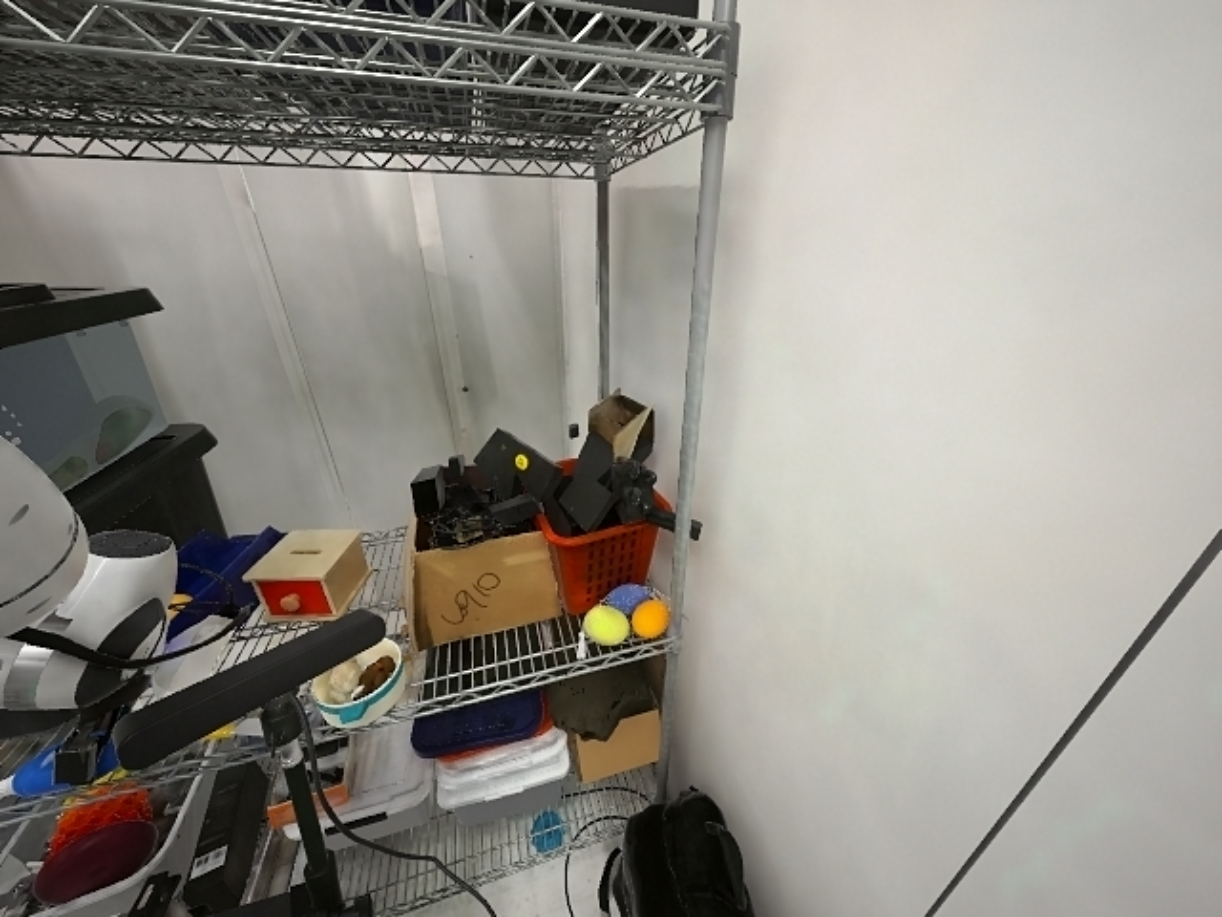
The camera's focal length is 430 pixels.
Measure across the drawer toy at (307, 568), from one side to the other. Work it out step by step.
Actual size ~ 18.5 cm
Edge pixels: (306, 531), (310, 620)
Apparent size = sqrt((310 - 306)**2 + (620 - 531)**2) = 89 px
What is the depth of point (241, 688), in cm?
32.6
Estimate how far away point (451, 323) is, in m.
1.44
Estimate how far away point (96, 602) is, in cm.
43.6
